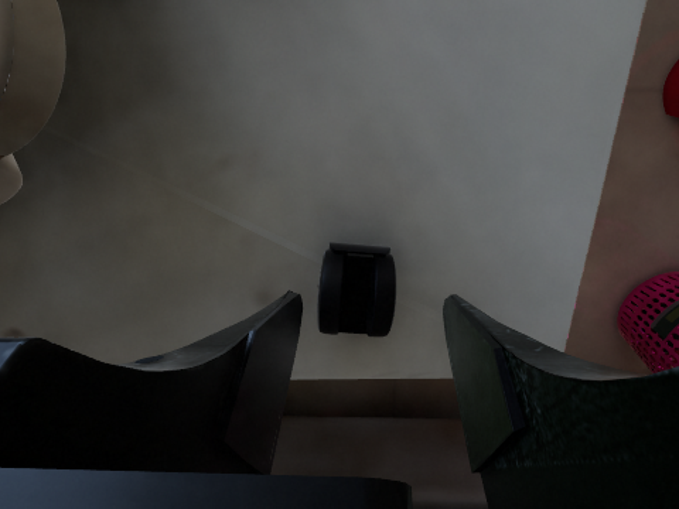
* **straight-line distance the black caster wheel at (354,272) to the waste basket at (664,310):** 69.7 cm
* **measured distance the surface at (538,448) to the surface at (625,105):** 68.7 cm
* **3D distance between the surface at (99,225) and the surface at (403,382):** 71.4 cm
